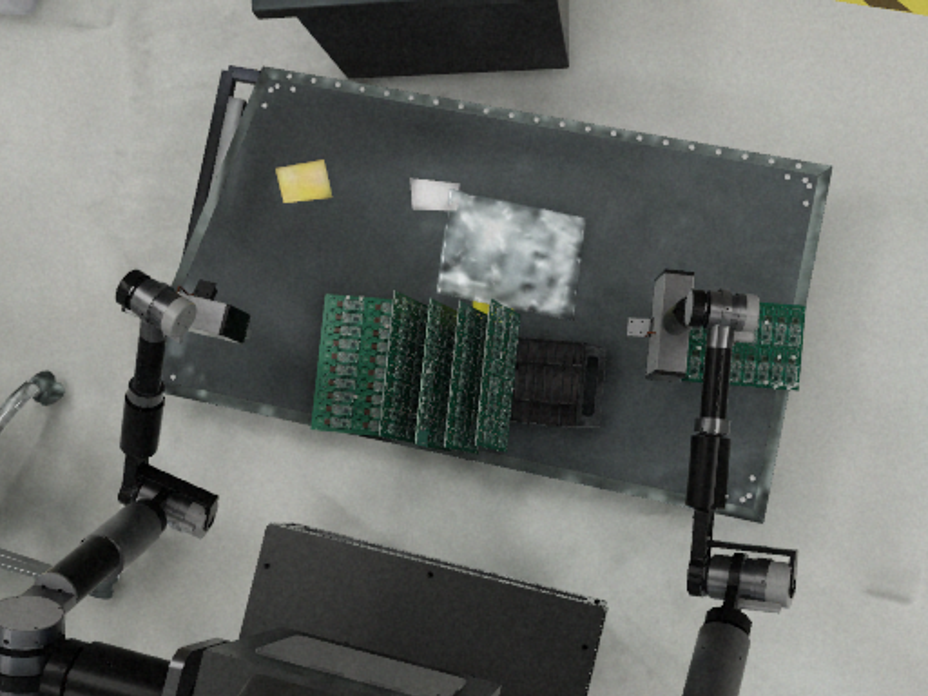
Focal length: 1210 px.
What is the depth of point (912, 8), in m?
2.064
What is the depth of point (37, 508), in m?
2.194
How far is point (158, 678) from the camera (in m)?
1.368
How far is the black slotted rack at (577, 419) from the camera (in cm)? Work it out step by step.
True span ≈ 13.9 cm
Edge pixels: (554, 427), (562, 340)
Span in the image = √((562 - 554)² + (427 - 340)²) = 87 px
Distance from the camera = focal length · true span / span in the image = 1210 · 13.9 / 87 = 193.3 cm
